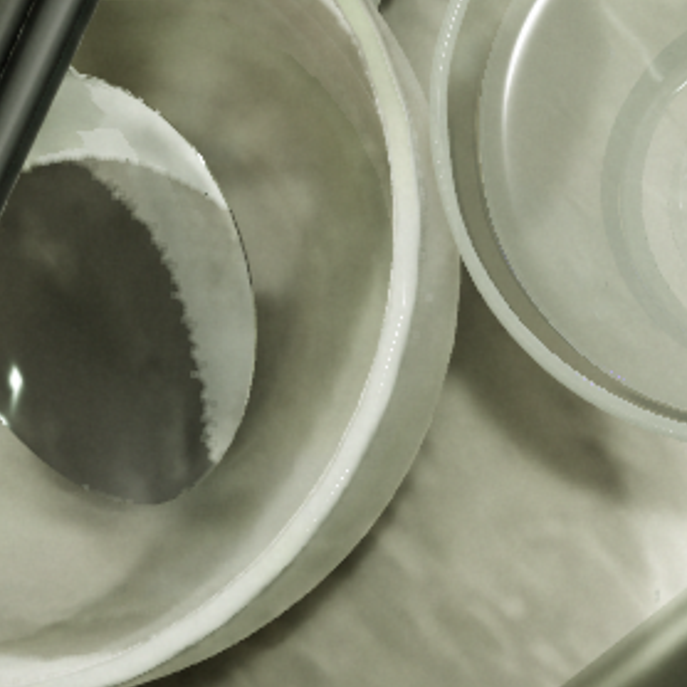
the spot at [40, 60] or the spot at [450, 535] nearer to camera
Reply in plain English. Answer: I'd say the spot at [40, 60].
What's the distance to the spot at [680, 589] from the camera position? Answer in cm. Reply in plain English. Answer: About 40.9 cm from the camera.
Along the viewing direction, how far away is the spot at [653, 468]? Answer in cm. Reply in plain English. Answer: Depth: 41.1 cm.
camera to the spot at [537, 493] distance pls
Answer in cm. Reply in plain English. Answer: Estimated at 41.4 cm.
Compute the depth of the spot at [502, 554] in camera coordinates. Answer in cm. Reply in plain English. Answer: Around 41.4 cm.
